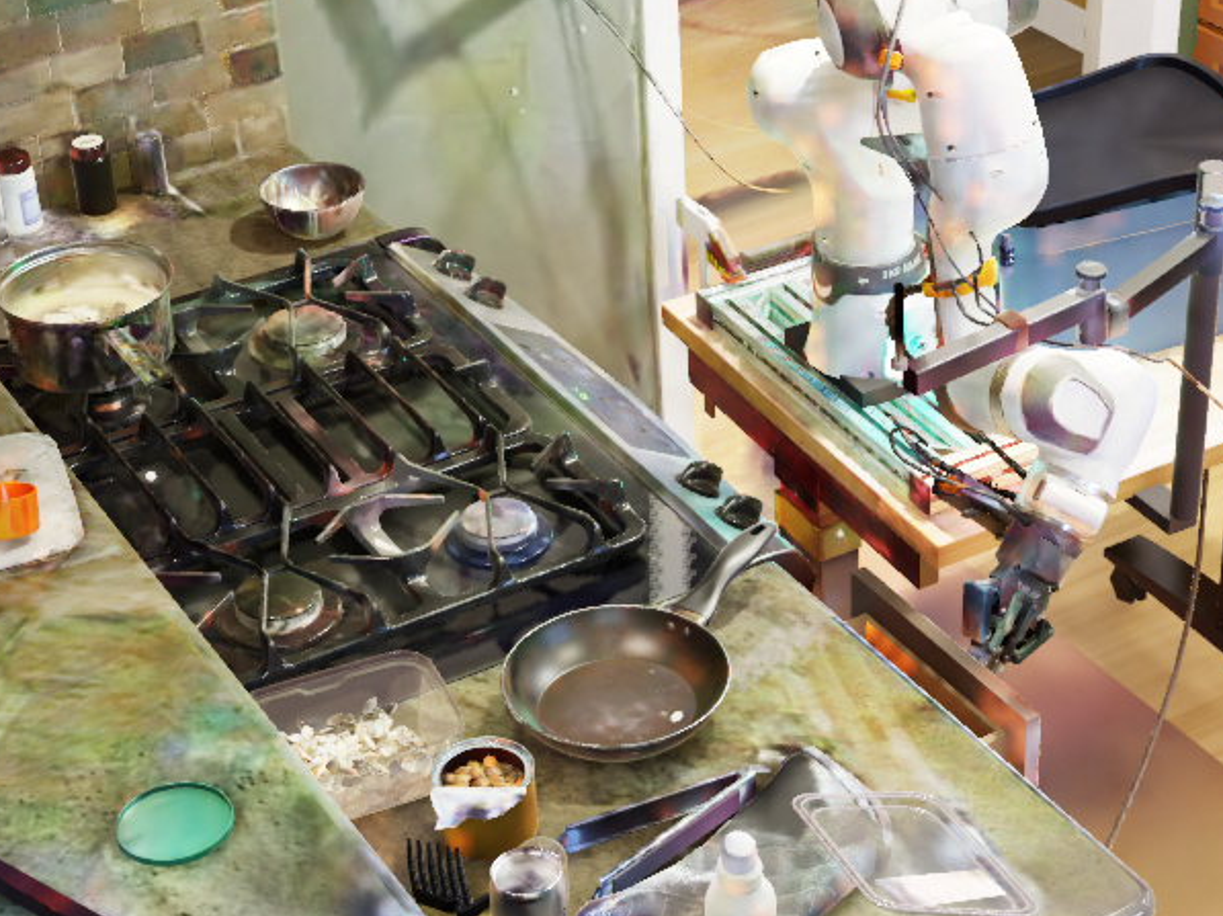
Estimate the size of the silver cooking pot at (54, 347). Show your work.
Real size ≈ 16.5 cm
Edges: (4, 318), (171, 313)
Apparent size = √((171 − 4)² + (318 − 313)²) = 167 px
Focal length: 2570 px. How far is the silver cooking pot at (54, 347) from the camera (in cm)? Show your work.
Depth = focal length × real size ÷ apparent size = 2570 × 16.5 ÷ 167 = 253.9 cm
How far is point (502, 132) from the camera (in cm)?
343.3
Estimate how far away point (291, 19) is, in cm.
318.0
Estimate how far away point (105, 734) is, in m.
1.98
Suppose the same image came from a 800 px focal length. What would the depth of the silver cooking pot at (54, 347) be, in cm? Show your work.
Depth = focal length × real size ÷ apparent size = 800 × 16.5 ÷ 167 = 79.0 cm
